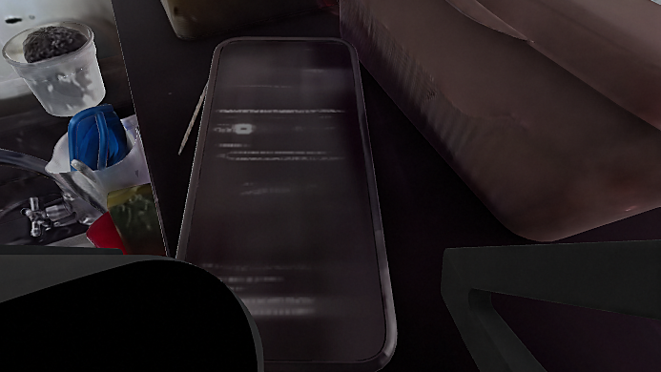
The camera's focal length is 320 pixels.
- how far is the black smartphone at pixel [278, 105] away from the gripper tips
[A] 3.7 inches
[B] 2.0 inches
[C] 6.9 inches
[D] 1.1 inches
- [A]
- how far is pixel [572, 116] away from the gripper tips
[A] 2.6 inches
[B] 1.8 inches
[C] 3.7 inches
- [C]
- how far is pixel [127, 138] away from the gripper tips
[A] 24.0 inches
[B] 40.2 inches
[C] 14.3 inches
[D] 8.5 inches
- [C]
- how far is pixel [458, 159] away from the gripper tips
[A] 0.8 inches
[B] 2.4 inches
[C] 4.2 inches
[D] 1.4 inches
- [C]
